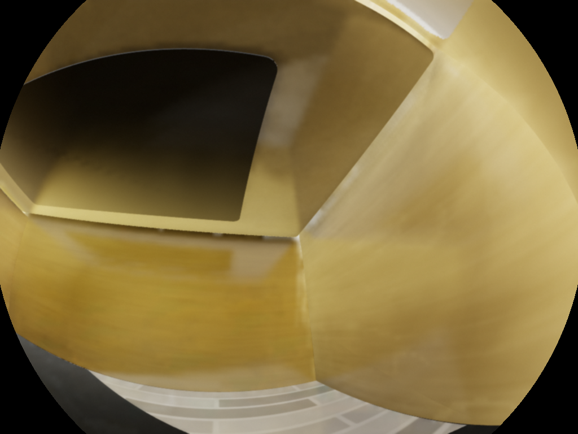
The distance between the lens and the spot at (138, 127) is 62 millimetres.
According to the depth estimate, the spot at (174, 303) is 122 millimetres from the camera.
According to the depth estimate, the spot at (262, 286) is 149 millimetres from the camera.
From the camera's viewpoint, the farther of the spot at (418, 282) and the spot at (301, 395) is the spot at (301, 395).
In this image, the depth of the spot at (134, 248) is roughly 128 millimetres.
